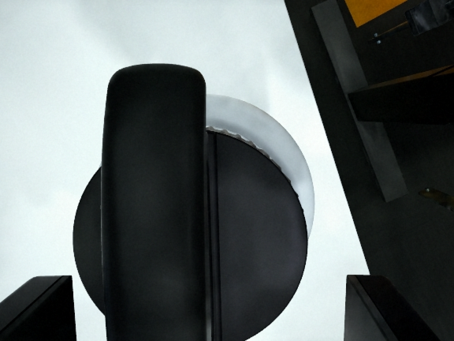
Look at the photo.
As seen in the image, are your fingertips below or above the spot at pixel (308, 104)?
Below
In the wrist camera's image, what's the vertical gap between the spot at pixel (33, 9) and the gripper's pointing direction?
Up 5.1 in
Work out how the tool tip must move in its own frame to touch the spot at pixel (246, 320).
Right 0.3 in / down 0.9 in / forward 1.4 in
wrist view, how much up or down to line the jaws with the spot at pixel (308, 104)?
Up 1.9 in
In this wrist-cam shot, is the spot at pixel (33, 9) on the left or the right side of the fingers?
Left
